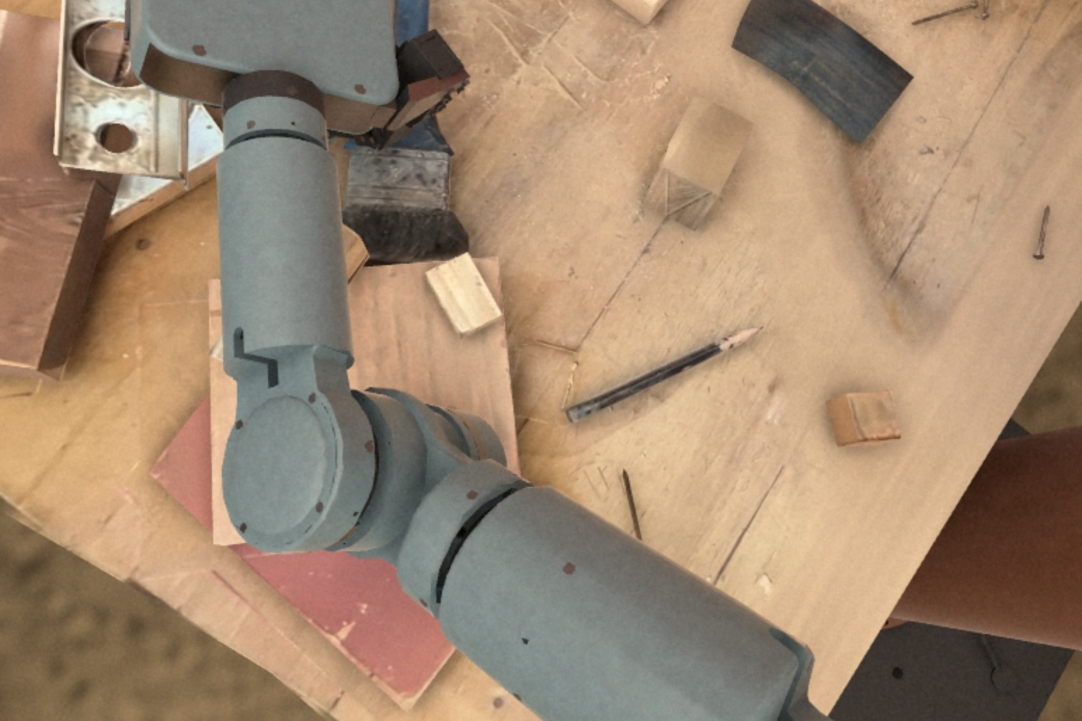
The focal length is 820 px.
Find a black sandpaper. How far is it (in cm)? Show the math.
Position in the image: (859, 82)
Edge pixels: (748, 4), (887, 110)
Apparent size = sqrt((887 - 748)^2 + (110 - 4)^2) = 175 px
Physical size: about 11.2 cm
Depth = focal length * physical size / apparent size = 820 * 11.2 / 175 = 52.5 cm
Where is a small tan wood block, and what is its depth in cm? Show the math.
Position in the image: (681, 178)
Edge pixels: (669, 218), (724, 108)
Apparent size = sqrt((724 - 669)^2 + (218 - 108)^2) = 123 px
Physical size: about 7.0 cm
Depth = focal length * physical size / apparent size = 820 * 7.0 / 123 = 46.7 cm
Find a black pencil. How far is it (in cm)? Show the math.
Position in the image: (657, 376)
Edge pixels: (567, 417), (761, 326)
Apparent size = sqrt((761 - 567)^2 + (417 - 326)^2) = 214 px
Physical size: about 12.6 cm
Depth = focal length * physical size / apparent size = 820 * 12.6 / 214 = 48.3 cm
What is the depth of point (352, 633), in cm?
40.5
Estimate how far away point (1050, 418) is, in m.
1.286
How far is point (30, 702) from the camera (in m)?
1.054
